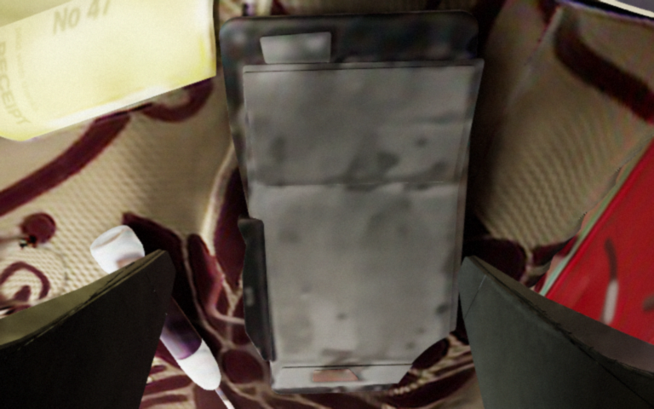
lateral move to align with the spot at [420, 87]:
1.1 inches to the right.
lateral move to align with the spot at [586, 119]:
3.2 inches to the right.
lateral move to align with the spot at [145, 214]:
2.3 inches to the left.
the spot at [420, 87] distance along gripper axis:
1.3 inches.
the spot at [586, 119] offset from the jaw tips along pointing direction:
1.4 inches.
estimated depth of the spot at [145, 214]:
6.7 inches.
